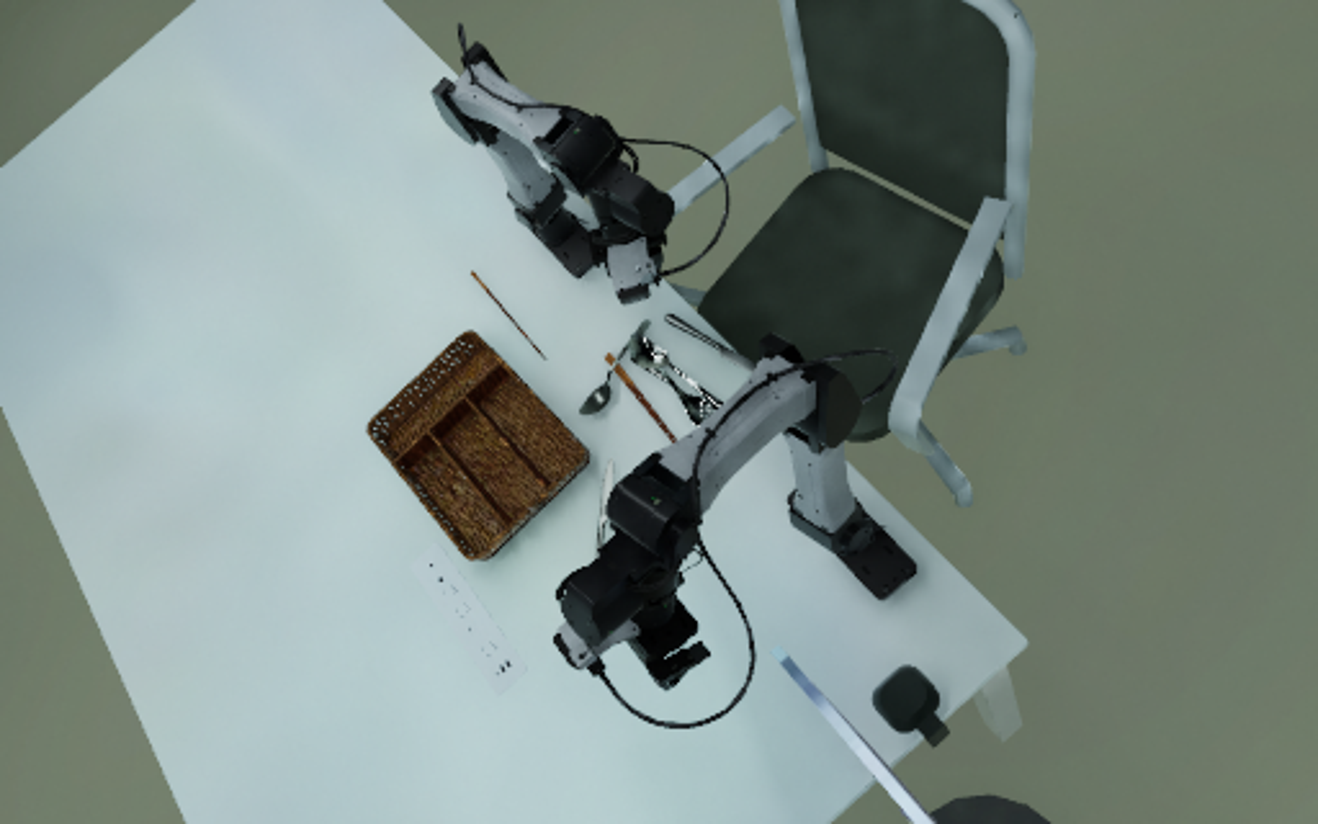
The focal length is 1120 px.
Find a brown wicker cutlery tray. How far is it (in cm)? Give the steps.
Position in the image: (474, 477)
Edge pixels: (418, 499), (533, 391)
Size in pixels = √((533 − 418)² + (499 − 391)²) = 158 px
Actual size ≈ 24.7 cm
Depth = focal length × actual size ÷ size in pixels = 1120 × 24.7 ÷ 158 = 175.1 cm
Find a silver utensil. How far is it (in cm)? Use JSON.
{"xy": [644, 359], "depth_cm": 175.6}
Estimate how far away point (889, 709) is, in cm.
140.4
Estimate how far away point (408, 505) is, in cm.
180.3
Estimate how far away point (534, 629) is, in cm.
164.4
